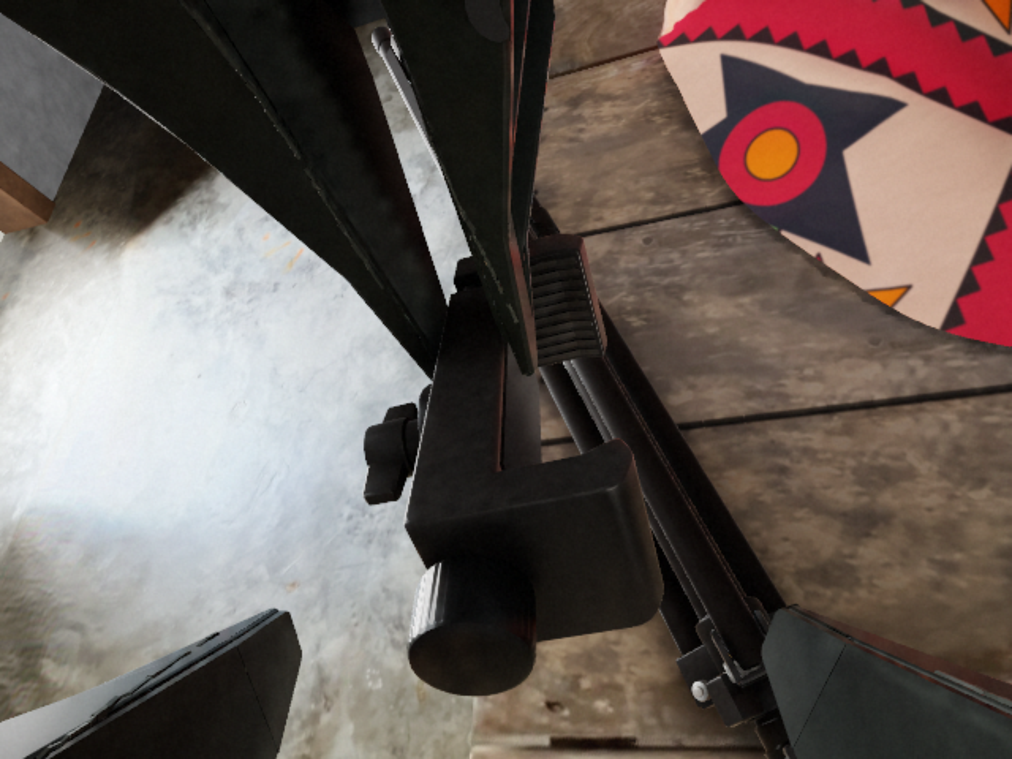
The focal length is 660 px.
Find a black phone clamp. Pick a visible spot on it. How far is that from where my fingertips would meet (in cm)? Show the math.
Where the fingertips would meet: pixel (531, 598), depth ≈ 9.6 cm
Black phone clamp: pixel (473, 516), depth ≈ 8.9 cm
Ahead = object depth - fingertip depth = 8.9 - 9.6 = -0.7 cm
Right of the fingertips ≈ -0.8 cm
Down from the fingertips ≈ -1.4 cm
Total distance = sqrt(ahead^2 + right^2 + down^2) = sqrt((-0.7)^2 + (-0.8)^2 + (-1.4)^2) = 1.8 cm
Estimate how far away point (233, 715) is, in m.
0.078
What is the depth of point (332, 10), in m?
0.129
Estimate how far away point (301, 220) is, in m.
0.103
